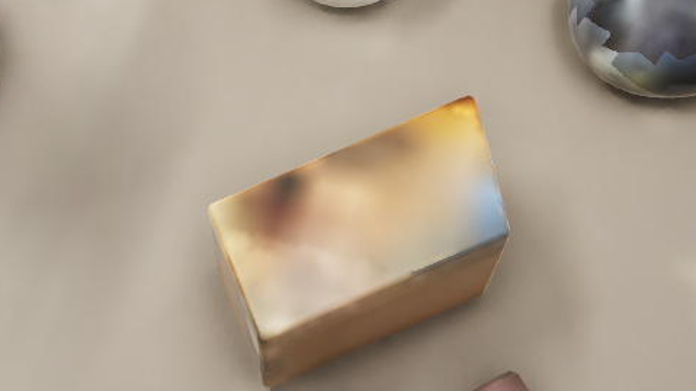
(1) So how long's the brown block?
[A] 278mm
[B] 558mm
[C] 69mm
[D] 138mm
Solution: C
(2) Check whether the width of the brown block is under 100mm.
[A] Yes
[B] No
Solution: A
